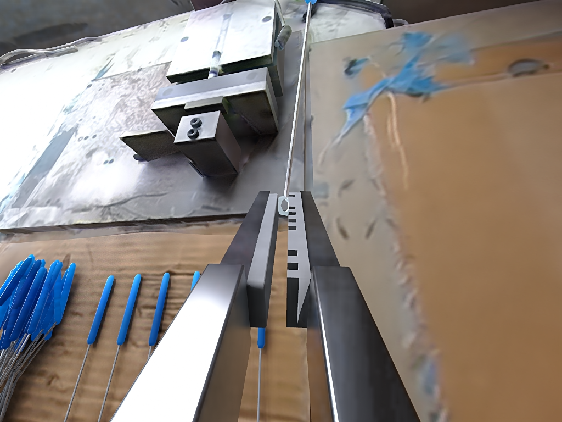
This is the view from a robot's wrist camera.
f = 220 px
I'm trying to figure out if the blue-tipped wire stick at (156, 314) or the spot at pixel (465, 398) is closer to the camera. Which?
=> the spot at pixel (465, 398)
I'm trying to figure out if the spot at pixel (103, 255) or the thin rod at (291, 154) is closer to the camera. Which?
=> the thin rod at (291, 154)
I'm trying to figure out if the spot at pixel (129, 286) or the spot at pixel (102, 139) is closer to the camera. Which?
=> the spot at pixel (129, 286)
How far away from the viewer does the spot at pixel (69, 280) sit (m)?
=> roughly 0.170 m
What's the distance from my viewpoint to the spot at pixel (136, 240) (m)?
=> roughly 0.179 m
Estimate the true distance between the thin rod at (291, 154) and the spot at pixel (465, 398). Answer in m.
=> roughly 0.133 m
Determine the distance from the blue-tipped wire stick at (156, 314) to the spot at pixel (102, 139). Answer in m.
=> roughly 0.213 m
